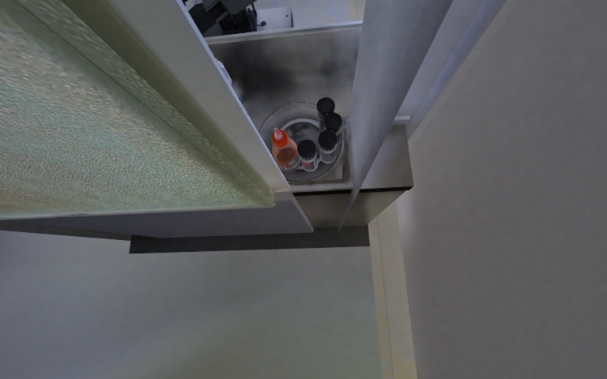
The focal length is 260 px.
Looking through the camera, the surface at [362, 189] is about 64cm away.
In this image, the depth of the surface at [405, 133] is roughly 65cm.
The photo places the surface at [334, 229] at a depth of 140cm.
